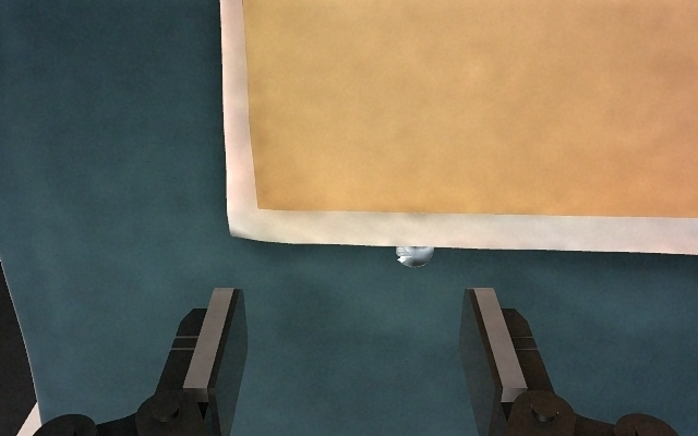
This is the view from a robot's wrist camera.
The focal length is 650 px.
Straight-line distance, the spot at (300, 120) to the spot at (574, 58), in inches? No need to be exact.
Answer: 3 in
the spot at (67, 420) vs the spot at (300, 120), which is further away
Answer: the spot at (300, 120)
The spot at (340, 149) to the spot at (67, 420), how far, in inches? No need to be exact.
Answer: 3 in
